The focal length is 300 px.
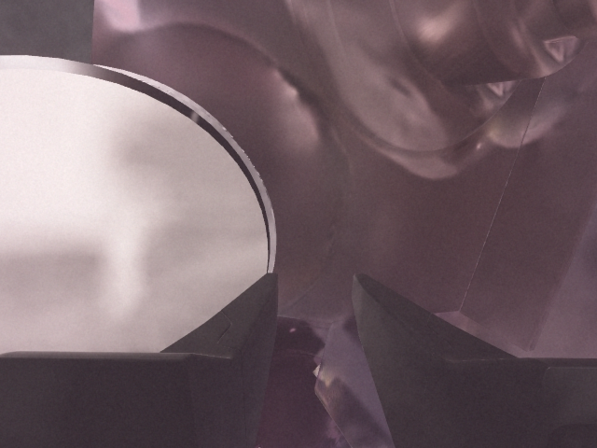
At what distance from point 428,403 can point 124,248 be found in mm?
104

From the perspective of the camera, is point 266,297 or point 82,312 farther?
point 82,312

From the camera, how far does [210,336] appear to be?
0.206 ft

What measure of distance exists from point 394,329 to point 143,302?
9.4 centimetres

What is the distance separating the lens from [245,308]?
0.252ft

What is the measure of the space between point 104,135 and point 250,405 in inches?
3.55

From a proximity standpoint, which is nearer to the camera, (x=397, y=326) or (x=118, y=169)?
(x=397, y=326)

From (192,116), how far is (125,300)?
7.3 cm

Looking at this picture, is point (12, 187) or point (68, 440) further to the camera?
point (12, 187)

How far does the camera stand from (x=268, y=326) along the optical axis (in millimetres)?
84

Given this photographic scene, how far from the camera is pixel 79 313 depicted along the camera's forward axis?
0.346 feet

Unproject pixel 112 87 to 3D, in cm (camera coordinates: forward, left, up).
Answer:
(9.2, 5.8, 4.3)

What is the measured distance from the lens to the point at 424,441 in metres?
0.062

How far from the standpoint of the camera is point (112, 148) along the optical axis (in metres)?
0.096

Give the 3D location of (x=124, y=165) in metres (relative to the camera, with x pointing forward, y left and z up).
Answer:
(0.099, 0.059, 0.020)

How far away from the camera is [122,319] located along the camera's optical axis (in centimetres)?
11.3

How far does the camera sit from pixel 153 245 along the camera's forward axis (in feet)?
0.364
